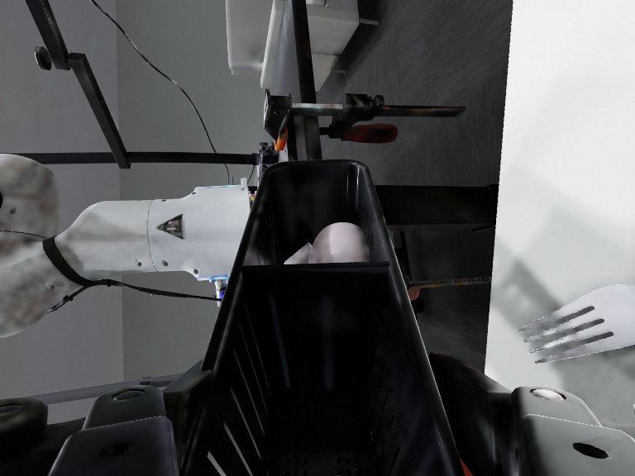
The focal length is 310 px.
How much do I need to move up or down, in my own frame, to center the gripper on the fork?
2.6 cm up
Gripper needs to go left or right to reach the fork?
right
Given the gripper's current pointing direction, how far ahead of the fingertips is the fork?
2.7 cm
